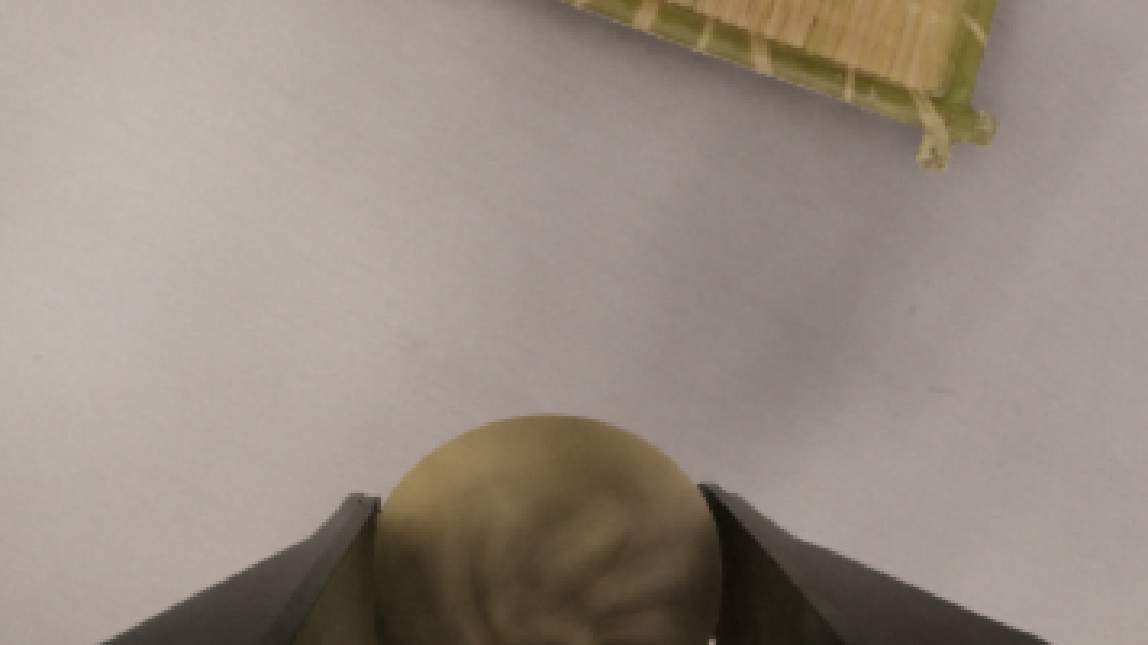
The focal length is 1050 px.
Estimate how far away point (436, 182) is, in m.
0.270
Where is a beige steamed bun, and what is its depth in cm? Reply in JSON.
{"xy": [611, 575], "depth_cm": 14.2}
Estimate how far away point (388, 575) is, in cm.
14.9
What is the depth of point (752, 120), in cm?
27.4
